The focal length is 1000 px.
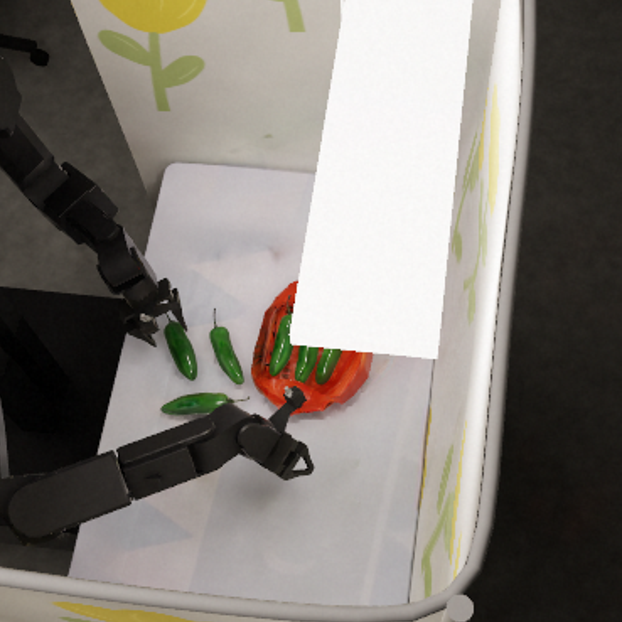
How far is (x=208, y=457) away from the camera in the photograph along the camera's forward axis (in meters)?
1.540

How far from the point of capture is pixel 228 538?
178.5cm

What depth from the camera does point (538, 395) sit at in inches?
104.33

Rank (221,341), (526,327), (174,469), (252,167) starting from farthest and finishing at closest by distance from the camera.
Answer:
(526,327) → (252,167) → (221,341) → (174,469)

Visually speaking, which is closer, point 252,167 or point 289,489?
point 289,489

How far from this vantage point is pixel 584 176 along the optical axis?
295.0cm

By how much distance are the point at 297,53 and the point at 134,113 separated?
1.241 feet

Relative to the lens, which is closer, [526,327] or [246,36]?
[246,36]

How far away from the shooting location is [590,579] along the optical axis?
2423 mm

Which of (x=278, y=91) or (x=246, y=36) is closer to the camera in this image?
(x=246, y=36)

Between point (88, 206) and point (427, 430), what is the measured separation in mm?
755

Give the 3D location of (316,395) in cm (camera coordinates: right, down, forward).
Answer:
(1.0, 15.6, 184.2)

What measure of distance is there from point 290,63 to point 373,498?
80.9 cm

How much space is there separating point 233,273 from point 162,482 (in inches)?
23.68

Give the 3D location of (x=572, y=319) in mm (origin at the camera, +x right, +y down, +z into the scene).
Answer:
(728, 23, 2744)

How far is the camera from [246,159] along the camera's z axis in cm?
211.9

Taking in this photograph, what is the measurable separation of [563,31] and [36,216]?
5.709 ft

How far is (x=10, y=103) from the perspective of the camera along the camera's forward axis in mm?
1715

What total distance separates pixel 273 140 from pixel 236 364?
475mm

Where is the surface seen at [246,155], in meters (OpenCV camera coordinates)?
(-0.132, -0.322, 2.108)

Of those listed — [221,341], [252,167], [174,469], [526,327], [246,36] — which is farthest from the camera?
[526,327]

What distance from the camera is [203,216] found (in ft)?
6.860

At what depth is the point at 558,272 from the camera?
281.2 cm
